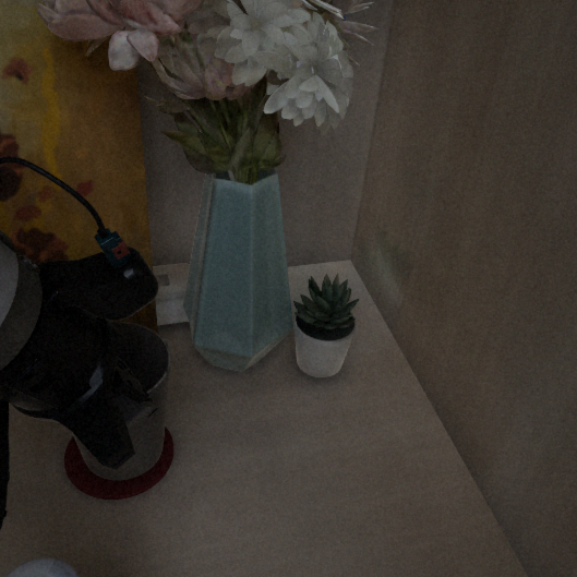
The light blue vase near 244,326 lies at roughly 0.614 m from the camera.
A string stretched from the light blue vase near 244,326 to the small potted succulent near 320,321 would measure 0.076 m.
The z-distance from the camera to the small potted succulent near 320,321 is 0.647 m.
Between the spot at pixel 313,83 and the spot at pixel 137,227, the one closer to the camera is the spot at pixel 313,83.
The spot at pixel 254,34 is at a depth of 0.433 m.
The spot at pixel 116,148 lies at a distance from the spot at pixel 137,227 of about 0.072 m.
